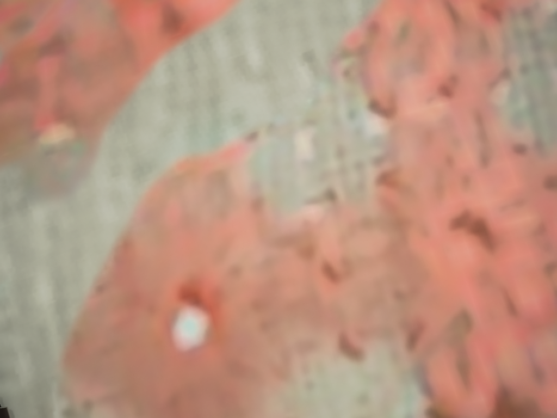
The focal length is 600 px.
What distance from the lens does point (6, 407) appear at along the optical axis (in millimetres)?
90

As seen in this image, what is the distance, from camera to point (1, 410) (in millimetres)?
88

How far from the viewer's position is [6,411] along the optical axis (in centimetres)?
8.9
